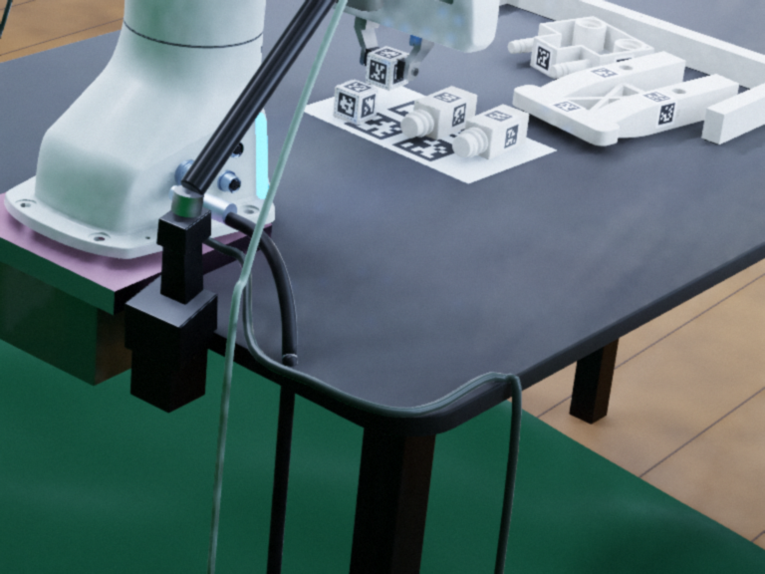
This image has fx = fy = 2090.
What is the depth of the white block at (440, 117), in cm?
199.7
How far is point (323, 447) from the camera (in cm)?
281.1
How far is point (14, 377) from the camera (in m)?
2.89
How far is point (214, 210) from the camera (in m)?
1.56
